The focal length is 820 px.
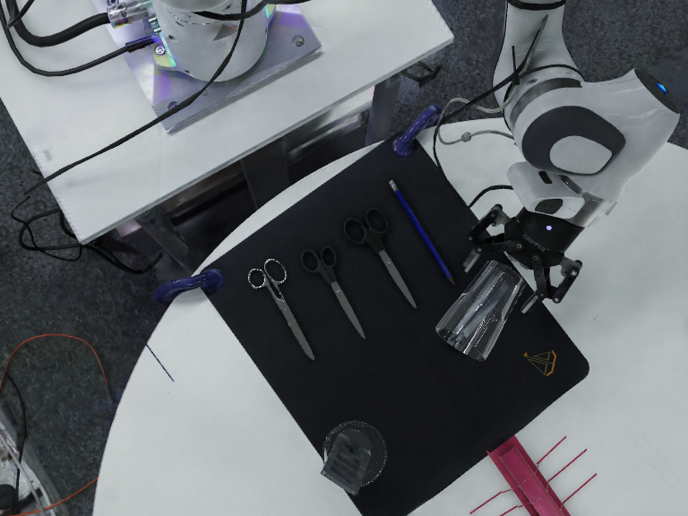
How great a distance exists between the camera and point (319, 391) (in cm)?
112.0

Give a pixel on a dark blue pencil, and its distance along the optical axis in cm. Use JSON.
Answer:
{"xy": [442, 267], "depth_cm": 114.4}

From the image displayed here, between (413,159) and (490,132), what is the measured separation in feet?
0.411

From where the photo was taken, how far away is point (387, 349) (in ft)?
3.709

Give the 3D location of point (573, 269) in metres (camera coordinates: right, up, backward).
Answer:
(0.288, -0.014, -1.032)

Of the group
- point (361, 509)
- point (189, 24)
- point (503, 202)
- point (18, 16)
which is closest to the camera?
point (18, 16)

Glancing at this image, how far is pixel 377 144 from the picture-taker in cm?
118.3

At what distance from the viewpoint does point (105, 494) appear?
1.095m

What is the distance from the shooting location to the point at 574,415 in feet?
3.683

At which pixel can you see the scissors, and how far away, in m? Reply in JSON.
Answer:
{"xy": [372, 236], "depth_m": 1.153}

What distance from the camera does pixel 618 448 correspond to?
3.662 ft

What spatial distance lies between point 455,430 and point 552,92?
48.0 centimetres

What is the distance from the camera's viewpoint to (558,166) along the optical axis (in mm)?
888

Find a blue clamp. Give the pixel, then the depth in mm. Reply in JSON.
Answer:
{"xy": [168, 289], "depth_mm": 1113}

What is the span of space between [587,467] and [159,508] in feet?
1.889

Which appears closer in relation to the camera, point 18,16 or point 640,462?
point 18,16

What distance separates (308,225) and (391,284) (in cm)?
14.3

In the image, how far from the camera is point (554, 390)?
1.126m

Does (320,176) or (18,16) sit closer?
(18,16)

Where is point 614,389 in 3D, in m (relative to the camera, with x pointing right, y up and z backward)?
(0.371, -0.180, -1.130)
